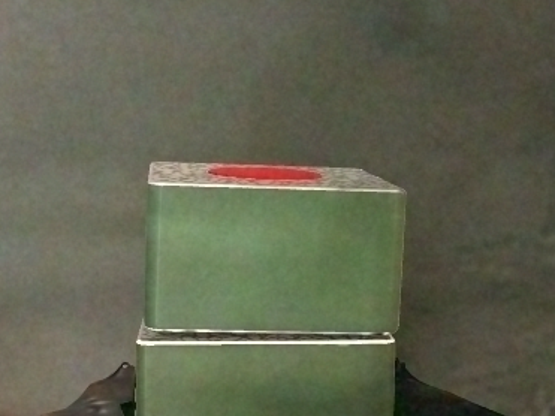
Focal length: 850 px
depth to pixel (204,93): 0.209 m
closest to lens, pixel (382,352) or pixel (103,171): Pixel (382,352)
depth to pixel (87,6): 0.202 m
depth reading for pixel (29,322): 0.213 m
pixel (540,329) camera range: 0.228 m
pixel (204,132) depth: 0.210 m
